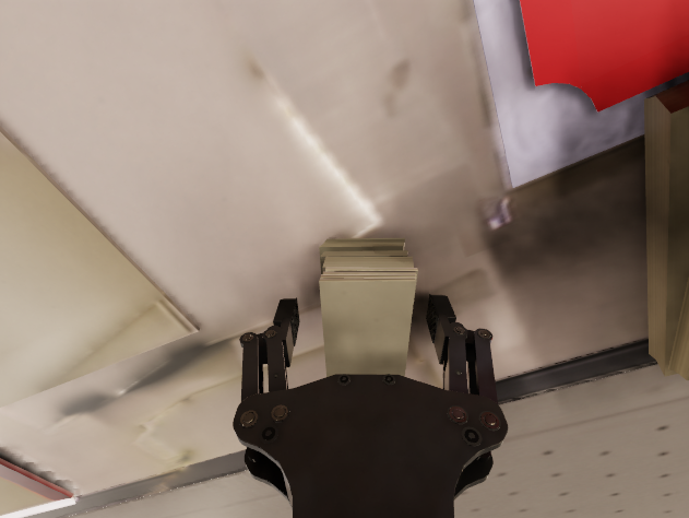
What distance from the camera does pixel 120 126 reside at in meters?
0.139

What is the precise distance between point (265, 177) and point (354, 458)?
114 millimetres

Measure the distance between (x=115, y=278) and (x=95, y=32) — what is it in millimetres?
113

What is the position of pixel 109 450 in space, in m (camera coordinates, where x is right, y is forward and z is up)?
(-0.197, 0.283, -0.160)

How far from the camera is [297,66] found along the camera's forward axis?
0.126m

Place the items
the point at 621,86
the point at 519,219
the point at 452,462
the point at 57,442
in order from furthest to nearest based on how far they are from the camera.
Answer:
the point at 57,442
the point at 519,219
the point at 621,86
the point at 452,462

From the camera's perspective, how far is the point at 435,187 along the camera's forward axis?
0.497 feet

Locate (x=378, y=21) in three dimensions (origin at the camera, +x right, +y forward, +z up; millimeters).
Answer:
(12, 118, 83)

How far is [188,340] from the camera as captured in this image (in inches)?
8.20

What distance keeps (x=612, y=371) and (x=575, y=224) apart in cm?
12.0

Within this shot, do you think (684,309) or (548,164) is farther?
(684,309)

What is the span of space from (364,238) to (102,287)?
145 millimetres

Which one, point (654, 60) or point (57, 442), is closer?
point (654, 60)

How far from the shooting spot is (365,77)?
0.128 metres

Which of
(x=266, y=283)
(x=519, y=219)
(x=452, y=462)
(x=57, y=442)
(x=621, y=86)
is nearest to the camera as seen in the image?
(x=452, y=462)

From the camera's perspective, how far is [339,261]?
0.146m

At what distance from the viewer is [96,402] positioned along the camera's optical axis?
246 mm

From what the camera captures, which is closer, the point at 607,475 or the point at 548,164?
the point at 548,164

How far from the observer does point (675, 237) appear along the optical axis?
0.476ft

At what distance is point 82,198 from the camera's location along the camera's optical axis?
157mm

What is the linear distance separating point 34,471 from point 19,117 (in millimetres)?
335

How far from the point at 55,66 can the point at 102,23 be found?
1.05 inches

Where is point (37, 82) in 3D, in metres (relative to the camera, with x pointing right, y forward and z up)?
(-0.119, 0.131, 0.068)
